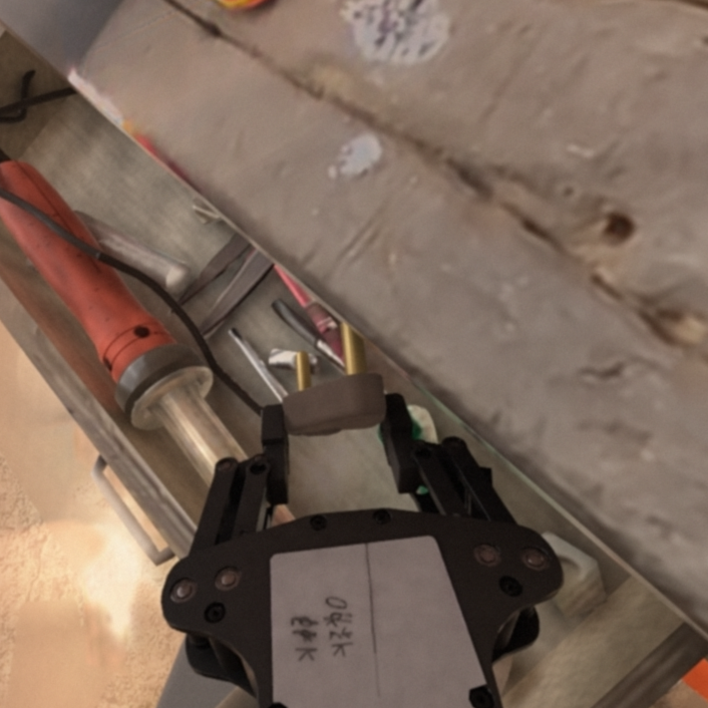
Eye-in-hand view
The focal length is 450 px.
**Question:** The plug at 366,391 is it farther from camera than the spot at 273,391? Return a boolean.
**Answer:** false

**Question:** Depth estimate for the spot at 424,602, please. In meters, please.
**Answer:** 0.094

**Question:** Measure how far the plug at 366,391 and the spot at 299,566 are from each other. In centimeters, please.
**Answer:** 5.4

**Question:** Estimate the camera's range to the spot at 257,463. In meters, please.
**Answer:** 0.134

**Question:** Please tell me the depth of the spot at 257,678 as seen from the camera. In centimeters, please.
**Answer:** 8.0

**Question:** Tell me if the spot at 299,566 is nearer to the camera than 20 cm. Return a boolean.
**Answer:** true

